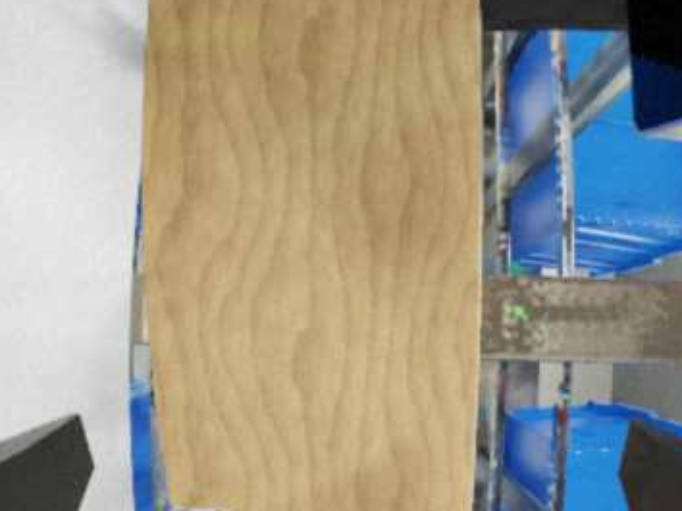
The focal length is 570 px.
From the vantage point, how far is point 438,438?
0.367 feet

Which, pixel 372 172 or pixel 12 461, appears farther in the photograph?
pixel 372 172

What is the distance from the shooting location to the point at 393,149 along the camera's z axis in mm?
109

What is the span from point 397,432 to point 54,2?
23.9 cm

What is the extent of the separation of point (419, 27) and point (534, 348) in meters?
0.172

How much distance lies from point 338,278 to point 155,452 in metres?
0.524

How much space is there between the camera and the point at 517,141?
867mm

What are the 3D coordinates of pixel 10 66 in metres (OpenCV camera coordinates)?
(-0.138, -0.082, 0.202)

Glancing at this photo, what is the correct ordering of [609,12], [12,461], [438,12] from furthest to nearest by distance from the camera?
1. [609,12]
2. [438,12]
3. [12,461]

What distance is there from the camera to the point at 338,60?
0.109 m

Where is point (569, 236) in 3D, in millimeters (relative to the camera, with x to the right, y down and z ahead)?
(208, -21, 488)

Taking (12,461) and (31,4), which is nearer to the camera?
(12,461)

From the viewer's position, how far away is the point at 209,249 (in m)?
0.113

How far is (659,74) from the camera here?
0.362 ft

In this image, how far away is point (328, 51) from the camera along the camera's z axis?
10.9 cm

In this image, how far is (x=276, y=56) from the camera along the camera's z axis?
0.110 m

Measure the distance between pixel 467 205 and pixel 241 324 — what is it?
51 millimetres
